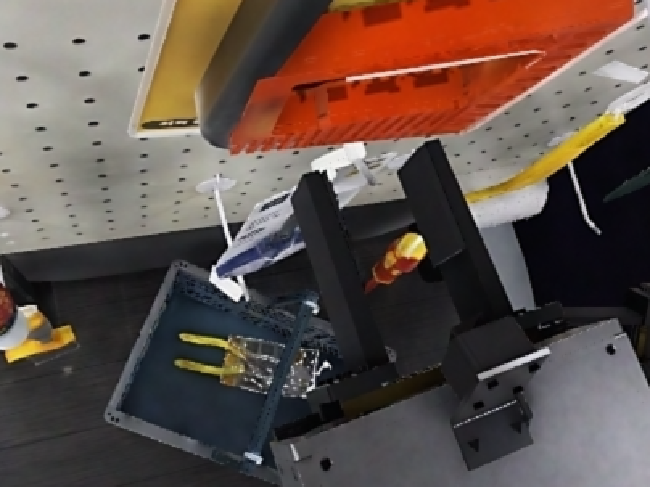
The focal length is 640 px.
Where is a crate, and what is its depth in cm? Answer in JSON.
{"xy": [166, 386], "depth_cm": 86.2}
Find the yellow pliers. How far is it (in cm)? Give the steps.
Location: (240, 367)
Endpoints: (222, 383), (232, 336)
Size in pixels = √((232 − 222)² + (383 − 336)²) = 48 px
True size ≈ 6.7 cm
Depth = focal length × true size / size in pixels = 640 × 6.7 / 48 = 89.3 cm
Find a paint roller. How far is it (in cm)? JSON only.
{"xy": [504, 200], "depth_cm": 44.9}
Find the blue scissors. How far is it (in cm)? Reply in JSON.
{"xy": [269, 219], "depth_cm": 32.9}
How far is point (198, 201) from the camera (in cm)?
56.3
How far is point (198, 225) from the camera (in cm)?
64.3
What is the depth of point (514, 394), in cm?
21.8
